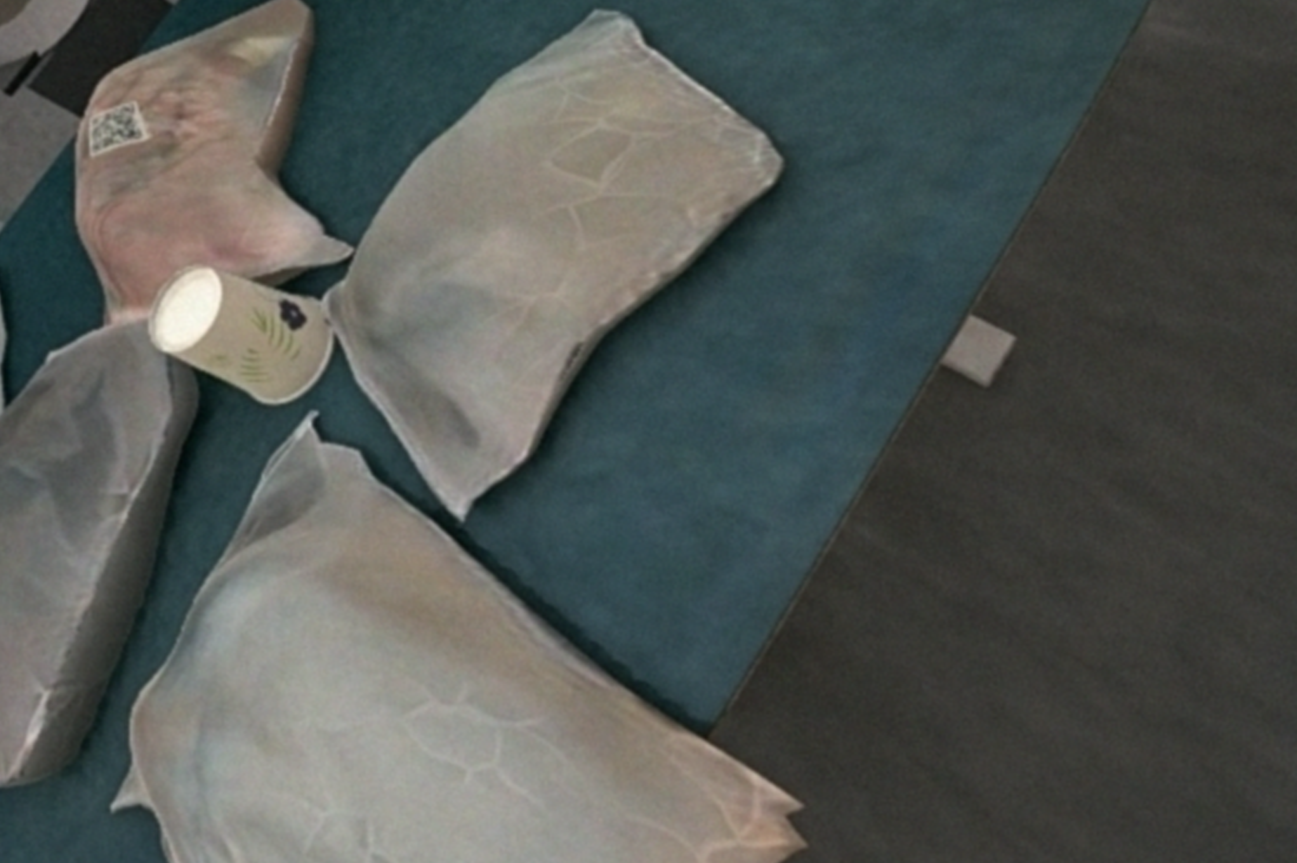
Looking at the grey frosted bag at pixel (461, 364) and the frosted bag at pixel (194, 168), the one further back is the frosted bag.
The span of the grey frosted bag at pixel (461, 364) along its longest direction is 10.3 inches.
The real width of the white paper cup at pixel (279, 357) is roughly 2.3 inches.
